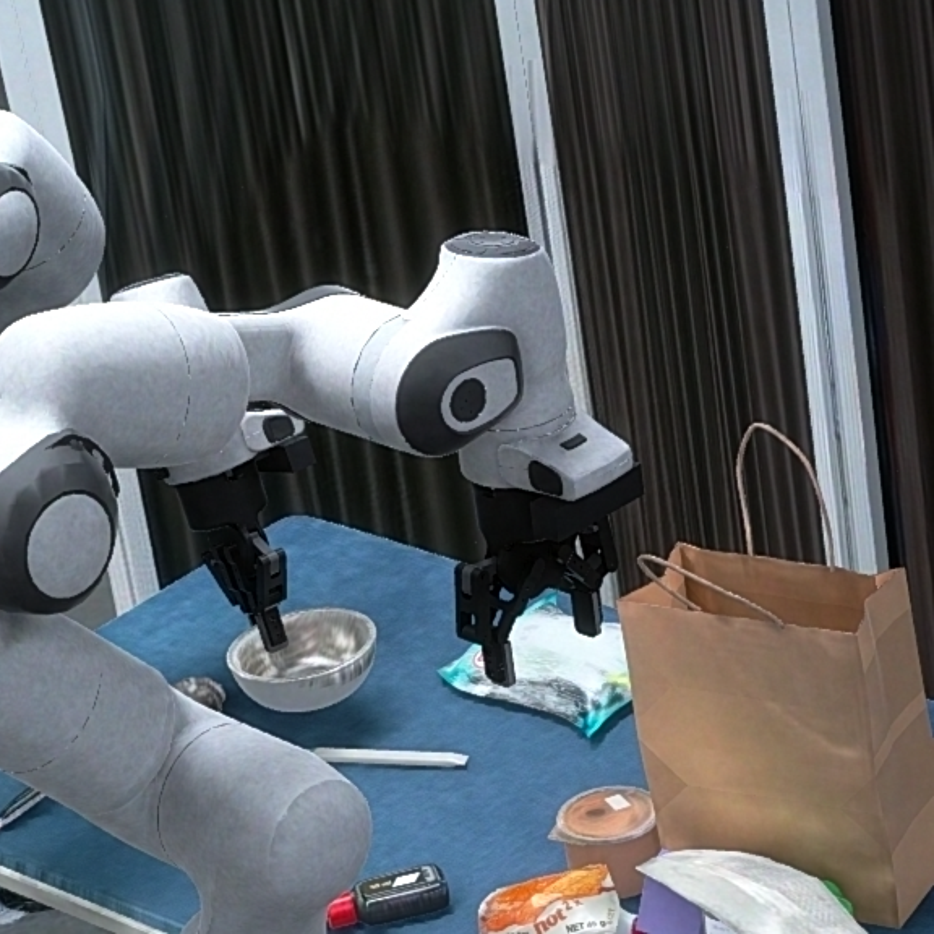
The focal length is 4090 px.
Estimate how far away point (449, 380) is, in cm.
283.2
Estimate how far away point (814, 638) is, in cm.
311.9
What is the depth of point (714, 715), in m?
3.207
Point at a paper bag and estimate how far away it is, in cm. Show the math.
Location: (795, 736)
Opposite edges: (634, 708), (919, 660)
Size in pixels = sqrt((919 - 634)^2 + (708 - 660)^2) = 289 px
True size ≈ 22.7 cm
Depth = focal length * true size / size in pixels = 4090 * 22.7 / 289 = 321.3 cm
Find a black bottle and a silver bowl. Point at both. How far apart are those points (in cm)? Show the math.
Black bottle: pixel (430, 897), depth ≈ 331.9 cm
Silver bowl: pixel (347, 641), depth ≈ 365.3 cm
Gap in the image plane ≈ 20.4 cm
Depth gap = 365.3 - 331.9 = 33.4 cm
Total distance = sqrt(gap in the image plane^2 + depth gap^2) = sqrt(20.4^2 + 33.4^2) = 39.1 cm
